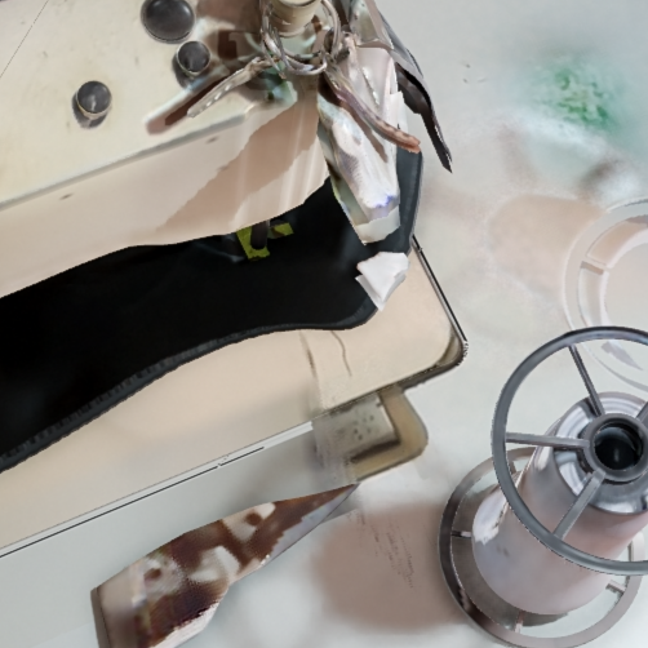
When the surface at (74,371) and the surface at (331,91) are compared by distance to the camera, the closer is the surface at (331,91).
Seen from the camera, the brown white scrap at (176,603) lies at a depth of 80.1 centimeters.
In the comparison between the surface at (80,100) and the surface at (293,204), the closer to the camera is the surface at (80,100).
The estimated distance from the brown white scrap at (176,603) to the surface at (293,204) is 17.2 centimeters.
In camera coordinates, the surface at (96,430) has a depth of 83.2 centimeters.
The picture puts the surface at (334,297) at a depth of 85.5 centimeters.
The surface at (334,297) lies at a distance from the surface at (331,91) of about 21.2 centimeters.
